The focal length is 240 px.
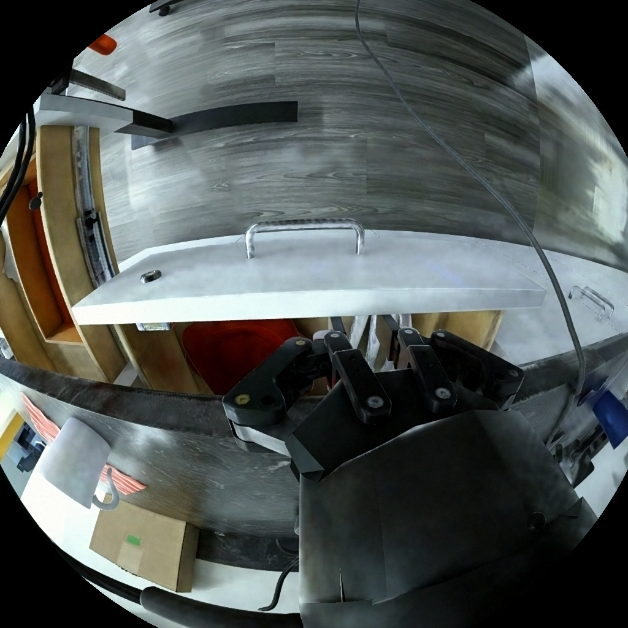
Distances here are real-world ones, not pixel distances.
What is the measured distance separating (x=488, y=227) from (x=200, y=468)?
1293 mm

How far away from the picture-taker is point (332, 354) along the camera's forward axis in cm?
11.0

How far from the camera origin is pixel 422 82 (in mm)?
573

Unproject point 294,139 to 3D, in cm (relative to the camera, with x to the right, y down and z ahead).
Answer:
(-7.3, -63.8, 72.2)

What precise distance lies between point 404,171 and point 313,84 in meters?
0.491

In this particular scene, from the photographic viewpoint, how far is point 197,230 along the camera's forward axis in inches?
34.60

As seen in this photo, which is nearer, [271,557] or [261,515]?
[261,515]

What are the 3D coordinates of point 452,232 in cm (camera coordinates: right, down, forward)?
(61.0, -35.9, 90.5)

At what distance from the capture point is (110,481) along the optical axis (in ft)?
0.501

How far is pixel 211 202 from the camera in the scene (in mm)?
824

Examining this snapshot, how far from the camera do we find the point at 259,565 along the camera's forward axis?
14.56 inches

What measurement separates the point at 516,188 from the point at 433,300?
1253 millimetres

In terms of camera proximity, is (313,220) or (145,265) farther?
(145,265)

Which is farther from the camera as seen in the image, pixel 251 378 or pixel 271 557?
pixel 271 557

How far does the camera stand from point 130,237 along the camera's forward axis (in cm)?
86.0

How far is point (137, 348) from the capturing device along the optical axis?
0.665 ft

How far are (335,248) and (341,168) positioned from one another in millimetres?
732
